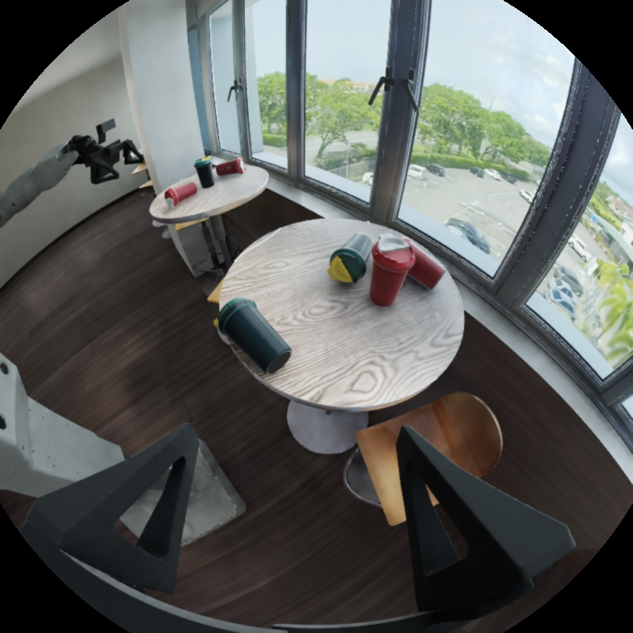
| the spot at (171,341) depth from viewpoint | 1724 mm |
| the dark cup near (208,180)/the red cup near (394,264) closer to camera | the red cup |
| shallower of the spot at (373,518) and the spot at (500,327) | the spot at (500,327) |
| farther item, the spot at (419,89) vs the spot at (307,518) | the spot at (307,518) |
| the spot at (316,203) camera range | 1053 mm |
| depth at the spot at (447,245) | 1061 mm |
